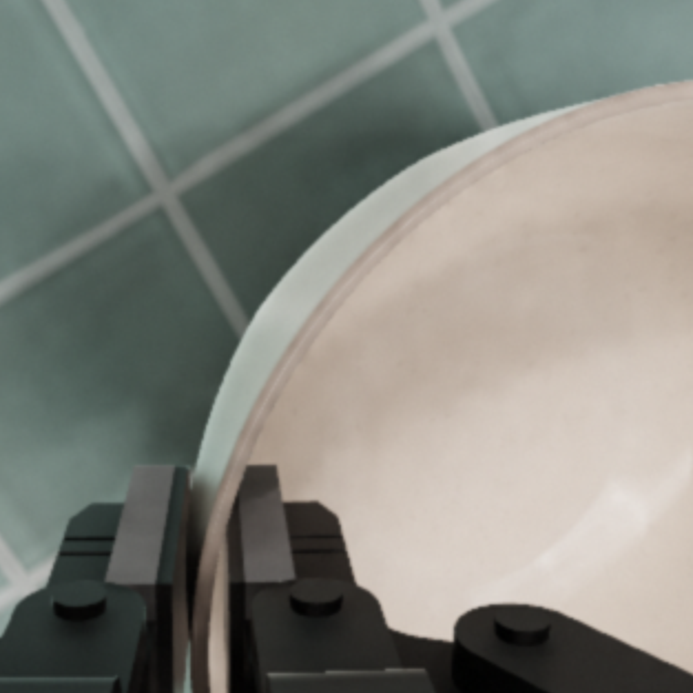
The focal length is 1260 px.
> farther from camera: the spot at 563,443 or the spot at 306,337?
the spot at 563,443
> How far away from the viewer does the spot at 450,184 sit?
about 12.5 centimeters
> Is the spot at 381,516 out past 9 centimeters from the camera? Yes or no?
yes
